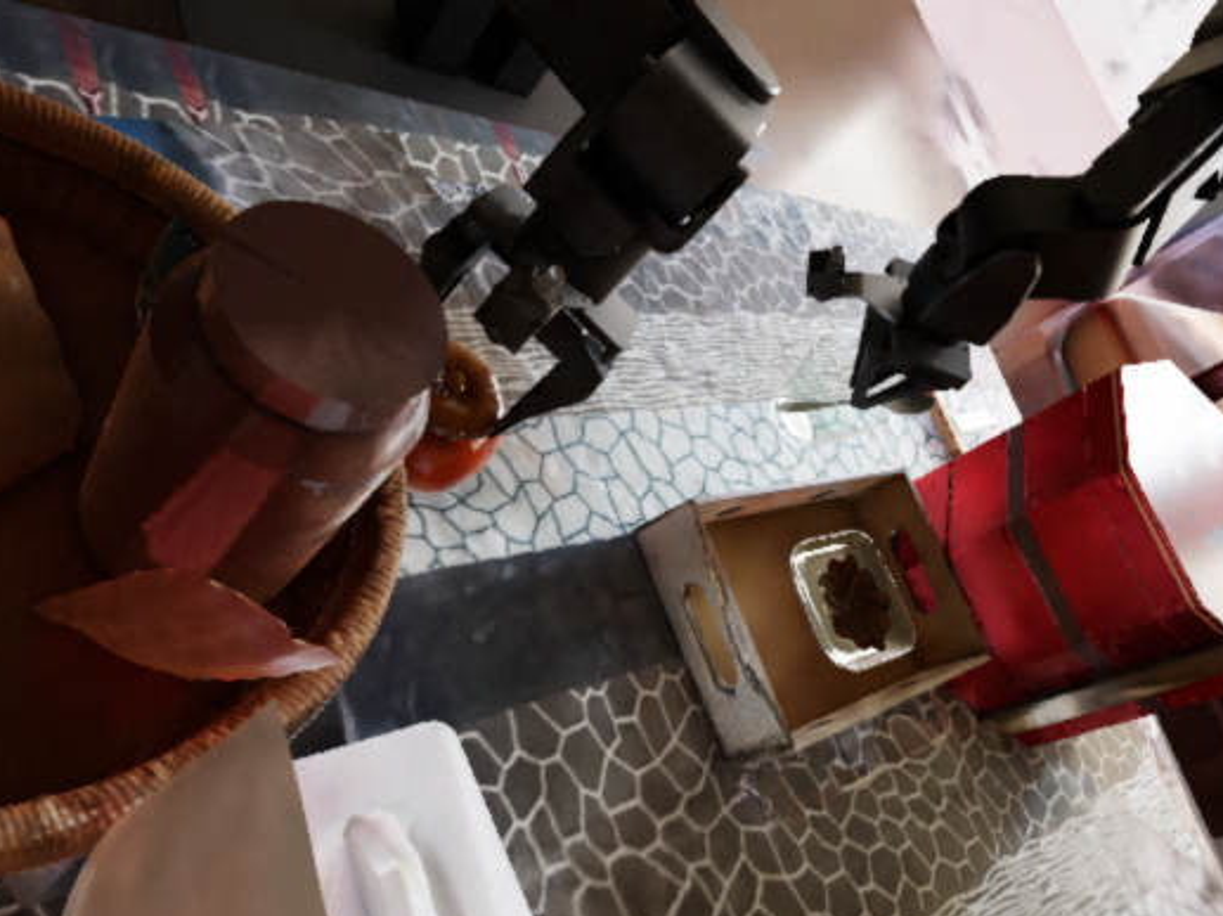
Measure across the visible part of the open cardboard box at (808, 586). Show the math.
True size ~ 17.4 cm
Edges: (769, 485), (861, 721)
Size in pixels = sqrt((861 - 769)**2 + (721 - 485)**2) = 253 px
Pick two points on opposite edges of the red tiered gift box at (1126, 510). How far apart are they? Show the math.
True size ~ 26.1 cm
Edges: (1092, 383), (1180, 707)
Size in pixels = sqrt((1180 - 1092)**2 + (707 - 383)**2) = 336 px
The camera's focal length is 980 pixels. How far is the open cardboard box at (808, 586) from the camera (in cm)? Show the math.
Depth = focal length * true size / size in pixels = 980 * 17.4 / 253 = 67.4 cm
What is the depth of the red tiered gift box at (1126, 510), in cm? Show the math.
Depth = focal length * true size / size in pixels = 980 * 26.1 / 336 = 76.1 cm
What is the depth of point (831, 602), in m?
0.759
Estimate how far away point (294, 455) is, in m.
0.354
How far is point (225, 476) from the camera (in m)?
0.363
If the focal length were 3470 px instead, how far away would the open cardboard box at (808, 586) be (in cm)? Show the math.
Depth = focal length * true size / size in pixels = 3470 * 17.4 / 253 = 238.6 cm
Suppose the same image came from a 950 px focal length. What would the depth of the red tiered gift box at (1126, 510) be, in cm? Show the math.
Depth = focal length * true size / size in pixels = 950 * 26.1 / 336 = 73.8 cm
